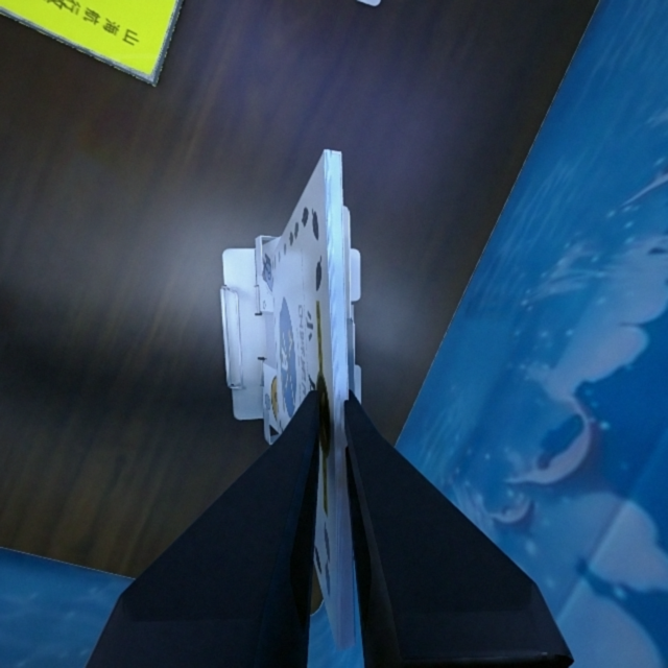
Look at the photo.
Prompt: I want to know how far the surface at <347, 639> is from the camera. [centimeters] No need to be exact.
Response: Looks like 10 centimetres.

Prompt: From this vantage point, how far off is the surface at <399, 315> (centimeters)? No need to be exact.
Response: 37 centimetres, roughly.

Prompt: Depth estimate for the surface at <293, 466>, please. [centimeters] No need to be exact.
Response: 6 centimetres.

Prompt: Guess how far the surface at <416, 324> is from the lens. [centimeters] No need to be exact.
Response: The camera is 38 centimetres from the surface at <416, 324>.

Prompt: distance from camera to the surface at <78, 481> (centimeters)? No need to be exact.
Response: Maybe 35 centimetres.

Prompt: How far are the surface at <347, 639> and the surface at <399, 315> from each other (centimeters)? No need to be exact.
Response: It's about 31 centimetres.

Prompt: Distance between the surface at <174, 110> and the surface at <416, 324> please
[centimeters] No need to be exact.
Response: 37 centimetres

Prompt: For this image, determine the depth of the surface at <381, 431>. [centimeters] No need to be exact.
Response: The depth is 39 centimetres.

